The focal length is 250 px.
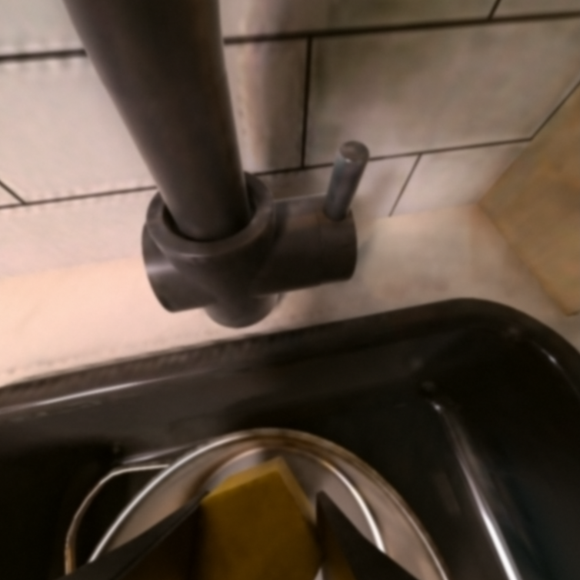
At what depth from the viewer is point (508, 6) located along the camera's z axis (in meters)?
0.066

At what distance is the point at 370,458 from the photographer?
0.133 meters

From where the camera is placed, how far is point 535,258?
11.3cm

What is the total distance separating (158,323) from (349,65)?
111 mm

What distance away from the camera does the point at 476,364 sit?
0.116m

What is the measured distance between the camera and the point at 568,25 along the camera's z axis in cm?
7.3

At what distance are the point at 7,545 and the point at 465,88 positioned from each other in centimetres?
23.4

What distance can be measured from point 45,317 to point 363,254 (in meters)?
0.144

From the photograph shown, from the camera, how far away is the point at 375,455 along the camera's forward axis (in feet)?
0.437

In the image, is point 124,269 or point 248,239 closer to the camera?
point 248,239

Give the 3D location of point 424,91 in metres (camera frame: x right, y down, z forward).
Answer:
(0.043, -0.064, 0.081)

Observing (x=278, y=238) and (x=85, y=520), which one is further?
(x=85, y=520)

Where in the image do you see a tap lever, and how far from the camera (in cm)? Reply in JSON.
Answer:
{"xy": [331, 204], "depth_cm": 7.0}

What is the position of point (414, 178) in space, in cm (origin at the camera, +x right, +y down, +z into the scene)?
(5.6, -5.0, 11.3)

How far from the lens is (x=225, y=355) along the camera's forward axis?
0.092 metres

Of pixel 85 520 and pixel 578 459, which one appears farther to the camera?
pixel 85 520

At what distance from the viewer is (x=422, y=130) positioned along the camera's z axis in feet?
0.303
